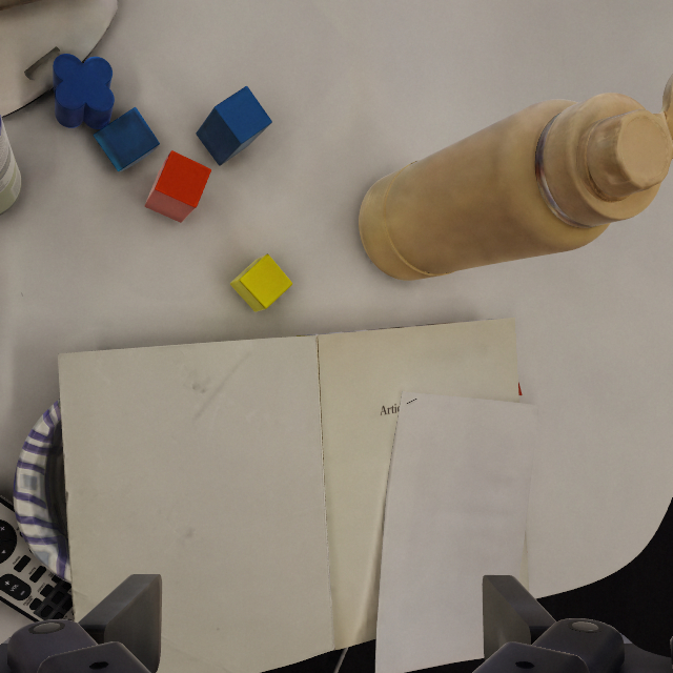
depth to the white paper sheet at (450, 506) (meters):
0.524
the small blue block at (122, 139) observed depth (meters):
0.449
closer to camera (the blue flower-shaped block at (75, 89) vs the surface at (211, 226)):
blue flower-shaped block at (75, 89)
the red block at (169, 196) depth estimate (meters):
0.420
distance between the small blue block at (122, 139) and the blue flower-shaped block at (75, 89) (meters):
0.045
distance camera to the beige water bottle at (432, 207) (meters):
0.433
